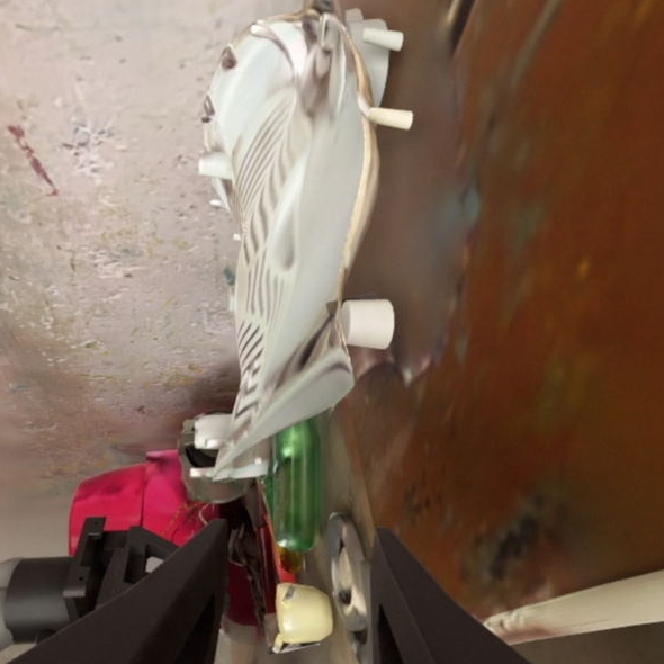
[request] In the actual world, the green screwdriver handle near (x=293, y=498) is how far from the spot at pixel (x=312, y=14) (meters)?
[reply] 0.272 m
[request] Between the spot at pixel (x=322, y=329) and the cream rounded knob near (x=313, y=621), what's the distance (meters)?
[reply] 0.234 m
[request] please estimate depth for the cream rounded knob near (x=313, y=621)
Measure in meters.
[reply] 0.349 m
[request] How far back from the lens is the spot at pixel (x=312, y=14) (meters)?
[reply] 0.265 m
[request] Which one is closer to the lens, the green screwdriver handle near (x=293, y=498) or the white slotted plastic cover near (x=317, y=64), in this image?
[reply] the white slotted plastic cover
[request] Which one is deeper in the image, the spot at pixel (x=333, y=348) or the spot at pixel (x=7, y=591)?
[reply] the spot at pixel (x=7, y=591)
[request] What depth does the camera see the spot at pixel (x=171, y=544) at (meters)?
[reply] 0.387 m
